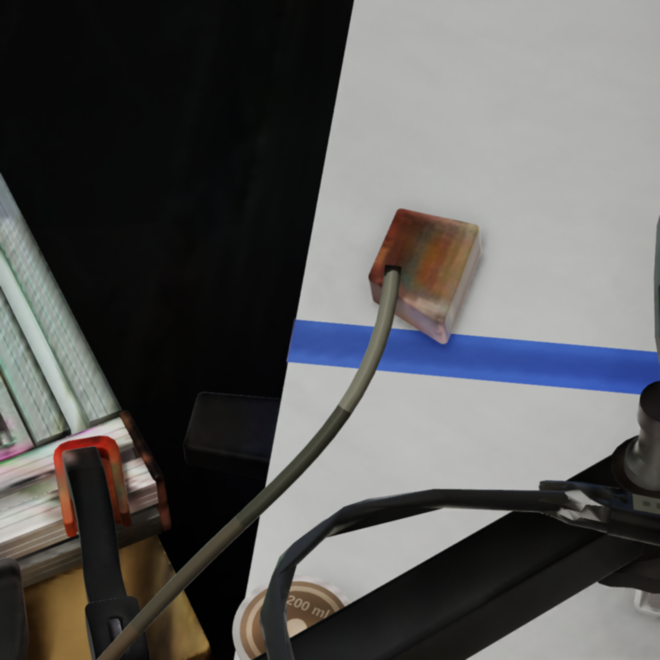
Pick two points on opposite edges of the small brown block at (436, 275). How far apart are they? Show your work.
True span ≈ 4.2 cm
Edge pixels: (378, 253), (468, 287)
Apparent span = √((468 - 378)² + (287 - 253)²) = 96 px
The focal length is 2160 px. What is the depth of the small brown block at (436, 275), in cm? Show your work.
Depth = focal length × true span / apparent span = 2160 × 4.2 / 96 = 94.5 cm
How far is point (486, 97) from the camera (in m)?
1.009
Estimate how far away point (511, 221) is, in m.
0.958
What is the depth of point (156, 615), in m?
0.499
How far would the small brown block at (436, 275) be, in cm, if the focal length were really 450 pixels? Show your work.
Depth = focal length × true span / apparent span = 450 × 4.2 / 96 = 19.7 cm
